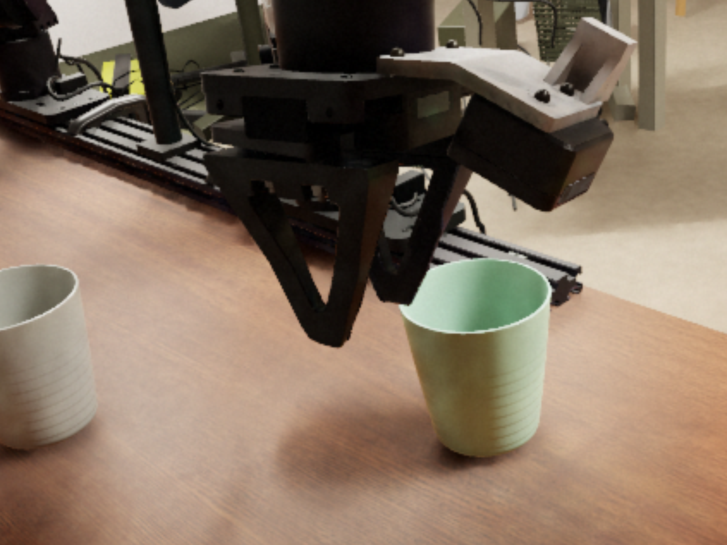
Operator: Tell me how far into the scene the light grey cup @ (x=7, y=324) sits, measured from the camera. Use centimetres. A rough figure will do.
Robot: 61
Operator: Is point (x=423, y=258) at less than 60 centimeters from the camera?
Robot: Yes
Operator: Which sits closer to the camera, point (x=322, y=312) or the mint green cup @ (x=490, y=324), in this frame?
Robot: point (x=322, y=312)
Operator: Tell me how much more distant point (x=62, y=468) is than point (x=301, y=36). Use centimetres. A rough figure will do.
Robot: 21
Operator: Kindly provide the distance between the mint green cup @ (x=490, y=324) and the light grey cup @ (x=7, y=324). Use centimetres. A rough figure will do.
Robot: 28
